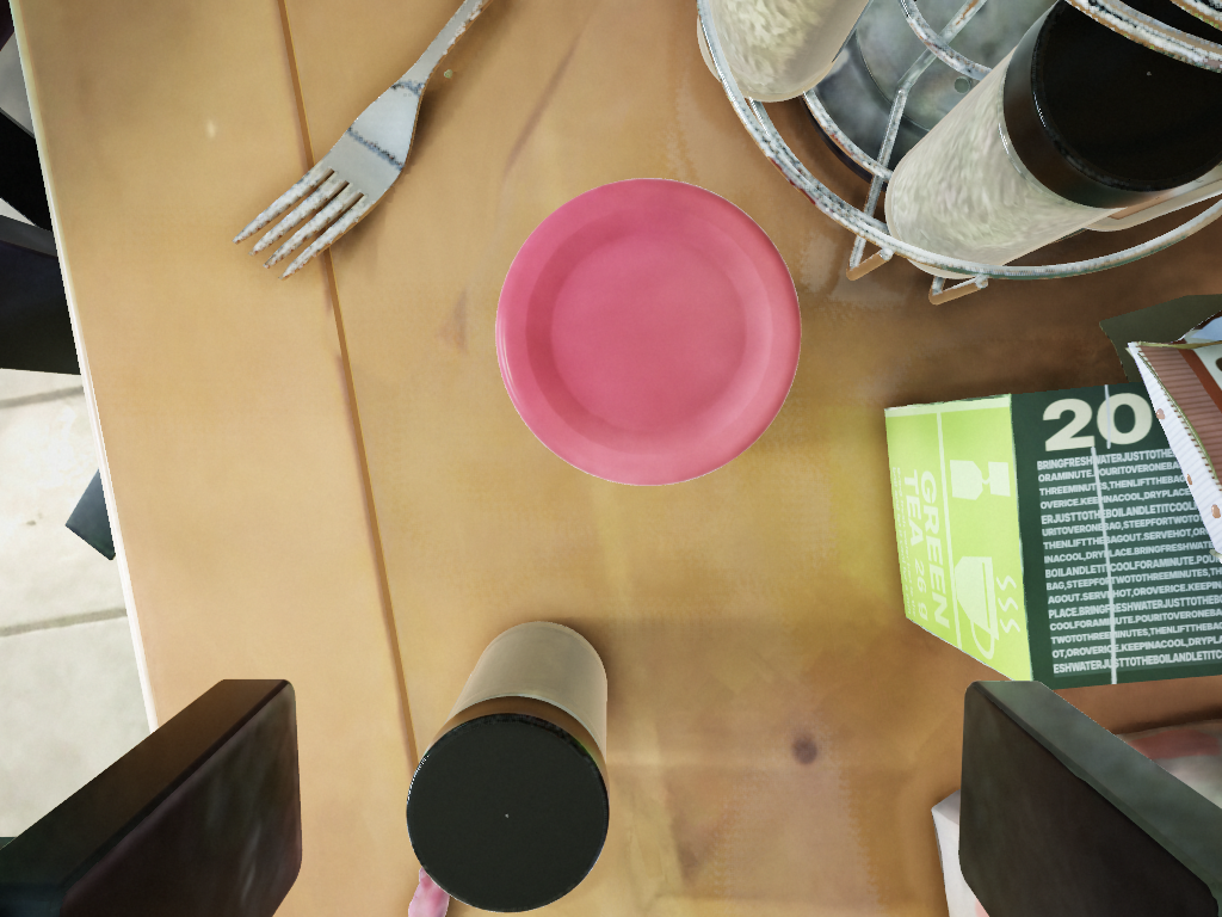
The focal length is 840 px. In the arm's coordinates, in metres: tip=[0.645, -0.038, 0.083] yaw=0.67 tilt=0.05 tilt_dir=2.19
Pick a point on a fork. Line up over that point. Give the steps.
Fork: pixel (365, 145)
Spot straight below the gripper: (615, 531)
Error right in the image ≈ -0.078 m
Error up in the image ≈ 0.123 m
Image right, in the arm's axes = (cos(yaw), sin(yaw)) = (cos(0.67), sin(0.67)) = (0.784, 0.621)
Image up, in the arm's axes = (-sin(yaw), cos(yaw)) = (-0.621, 0.784)
Move = error right * image right + error up * image up = -0.078 * (0.784, 0.621) + 0.123 * (-0.621, 0.784) = (-0.138, 0.048) m
Target = tip + move = (0.645, -0.038) + (-0.138, 0.048) = (0.507, 0.010) m
Length of the move = sqrt((-0.138)^2 + 0.048^2) = 0.146 m
Lined up before the move (within 0.02 m)? 0.146 >= 0.02, so no
